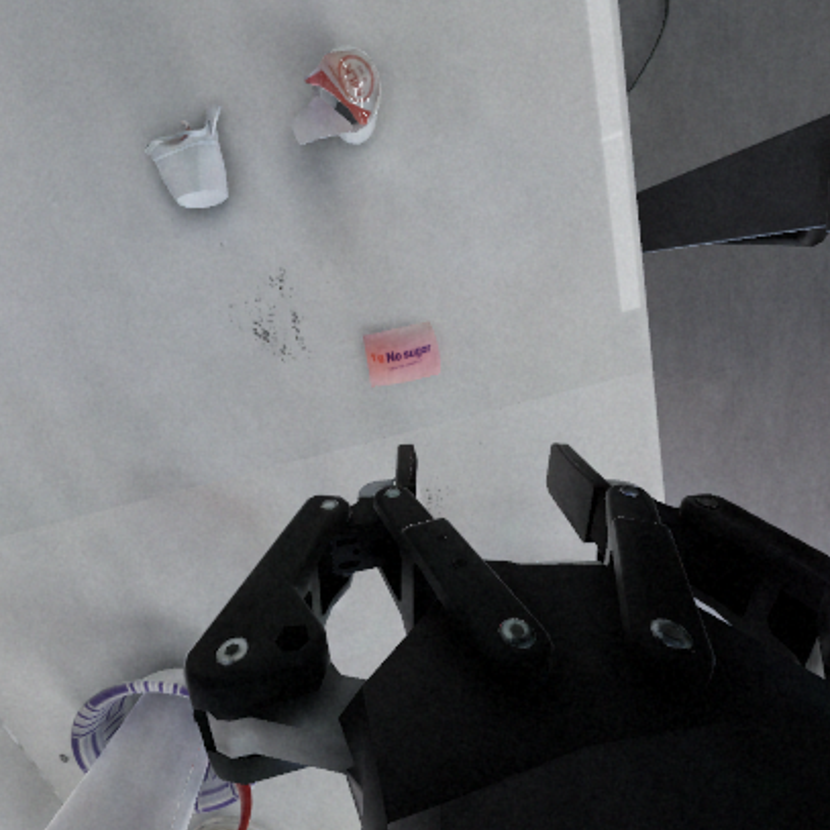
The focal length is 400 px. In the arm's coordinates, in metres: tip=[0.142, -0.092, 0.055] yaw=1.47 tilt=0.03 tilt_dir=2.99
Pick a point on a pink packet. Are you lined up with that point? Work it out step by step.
Pink packet: pixel (406, 351)
Going straight down, the gripper lands at: (449, 397)
Gap right in the picture ~ -0.029 m
Gap up in the picture ~ 0.031 m
Picture right, in the arm's axes = (cos(yaw), sin(yaw)) = (cos(1.47), sin(1.47)) = (0.101, 0.995)
Picture up, in the arm's axes = (-sin(yaw), cos(yaw)) = (-0.995, 0.101)
Move = gap right * picture right + gap up * picture up = -0.029 * (0.101, 0.995) + 0.031 * (-0.995, 0.101) = (-0.034, -0.026) m
Goal = tip + move = (0.142, -0.092) + (-0.034, -0.026) = (0.108, -0.118) m
Distance to move = sqrt((-0.034)**2 + (-0.026)**2) = 0.043 m
Lined up (within 0.02 m)? 0.043 >= 0.02, so no
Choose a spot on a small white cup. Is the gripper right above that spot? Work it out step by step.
Small white cup: pixel (202, 170)
Going straight down, the gripper lands at: (449, 397)
Gap right in the picture ~ -0.138 m
Gap up in the picture ~ 0.131 m
Picture right, in the arm's axes = (cos(yaw), sin(yaw)) = (cos(1.47), sin(1.47)) = (0.101, 0.995)
Picture up, in the arm's axes = (-sin(yaw), cos(yaw)) = (-0.995, 0.101)
Move = gap right * picture right + gap up * picture up = -0.138 * (0.101, 0.995) + 0.131 * (-0.995, 0.101) = (-0.144, -0.124) m
Goal = tip + move = (0.142, -0.092) + (-0.144, -0.124) = (-0.002, -0.216) m
Distance to move = sqrt((-0.144)**2 + (-0.124)**2) = 0.190 m
Lined up (within 0.02 m)? 0.190 >= 0.02, so no
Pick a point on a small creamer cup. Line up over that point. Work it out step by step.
Small creamer cup: pixel (353, 90)
Going straight down, the gripper lands at: (449, 397)
Gap right in the picture ~ -0.055 m
Gap up in the picture ~ 0.160 m
Picture right, in the arm's axes = (cos(yaw), sin(yaw)) = (cos(1.47), sin(1.47)) = (0.101, 0.995)
Picture up, in the arm's axes = (-sin(yaw), cos(yaw)) = (-0.995, 0.101)
Move = gap right * picture right + gap up * picture up = -0.055 * (0.101, 0.995) + 0.160 * (-0.995, 0.101) = (-0.165, -0.039) m
Goal = tip + move = (0.142, -0.092) + (-0.165, -0.039) = (-0.023, -0.131) m
Distance to move = sqrt((-0.165)**2 + (-0.039)**2) = 0.170 m
Lined up before the move (within 0.02 m)? 0.170 >= 0.02, so no
